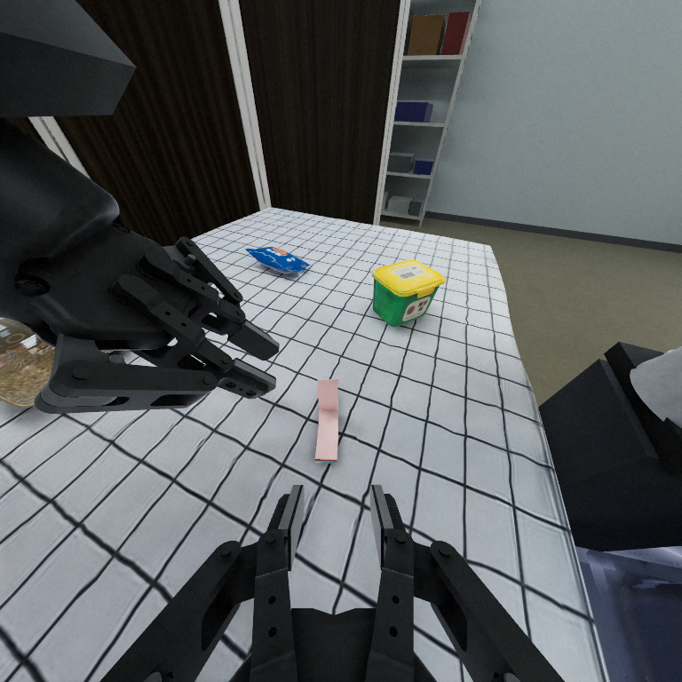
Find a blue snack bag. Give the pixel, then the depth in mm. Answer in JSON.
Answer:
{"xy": [265, 256], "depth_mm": 433}

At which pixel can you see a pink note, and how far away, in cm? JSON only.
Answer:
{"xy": [326, 396], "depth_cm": 22.2}

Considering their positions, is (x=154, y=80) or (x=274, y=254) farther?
(x=154, y=80)

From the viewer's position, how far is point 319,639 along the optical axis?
73mm

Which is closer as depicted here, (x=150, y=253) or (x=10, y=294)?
(x=10, y=294)

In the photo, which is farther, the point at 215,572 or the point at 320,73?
the point at 320,73

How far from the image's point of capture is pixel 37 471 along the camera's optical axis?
0.629ft

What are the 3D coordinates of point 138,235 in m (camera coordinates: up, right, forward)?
(0.064, -0.123, 0.137)

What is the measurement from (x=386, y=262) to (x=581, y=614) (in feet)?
1.645

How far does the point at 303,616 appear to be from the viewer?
8.0cm

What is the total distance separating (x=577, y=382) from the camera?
33.9 cm

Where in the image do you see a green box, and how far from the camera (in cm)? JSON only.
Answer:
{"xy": [384, 299], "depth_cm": 32.5}

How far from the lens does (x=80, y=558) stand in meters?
0.155

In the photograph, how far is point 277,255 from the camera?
433mm

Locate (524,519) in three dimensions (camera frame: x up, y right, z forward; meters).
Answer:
(-0.142, 0.145, 0.180)

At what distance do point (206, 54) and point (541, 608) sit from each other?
1.198 metres

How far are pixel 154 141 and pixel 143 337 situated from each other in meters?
0.946

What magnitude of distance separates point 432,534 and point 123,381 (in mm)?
219

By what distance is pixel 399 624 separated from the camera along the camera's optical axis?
0.238 ft

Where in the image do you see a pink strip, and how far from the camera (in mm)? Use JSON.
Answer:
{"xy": [324, 435], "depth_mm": 215}

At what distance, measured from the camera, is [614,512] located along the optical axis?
11.65 inches
